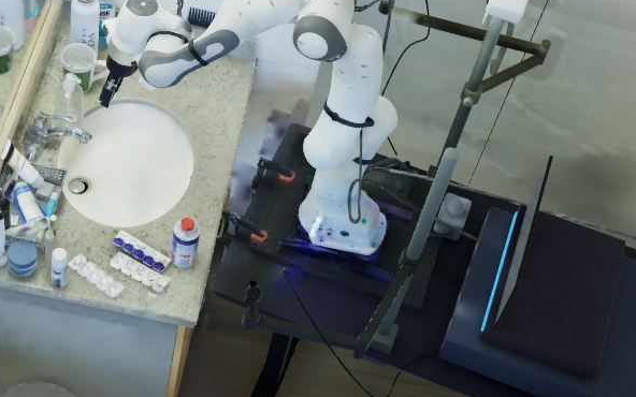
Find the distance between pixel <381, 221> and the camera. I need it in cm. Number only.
333
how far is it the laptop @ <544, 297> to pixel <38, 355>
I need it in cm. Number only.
132
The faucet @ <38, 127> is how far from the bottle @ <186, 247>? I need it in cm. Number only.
51
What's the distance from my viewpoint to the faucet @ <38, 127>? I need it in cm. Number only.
330
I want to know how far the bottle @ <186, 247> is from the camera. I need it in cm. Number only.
314
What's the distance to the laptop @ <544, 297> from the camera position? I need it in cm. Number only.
316
